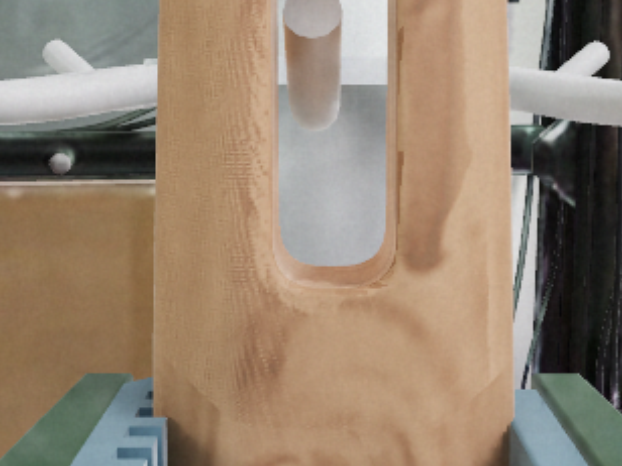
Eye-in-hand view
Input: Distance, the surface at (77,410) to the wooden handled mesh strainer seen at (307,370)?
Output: 16 mm
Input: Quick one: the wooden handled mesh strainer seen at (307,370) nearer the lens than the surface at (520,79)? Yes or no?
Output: yes
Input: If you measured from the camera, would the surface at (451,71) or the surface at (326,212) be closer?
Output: the surface at (451,71)
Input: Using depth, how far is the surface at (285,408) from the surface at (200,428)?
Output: 6 mm
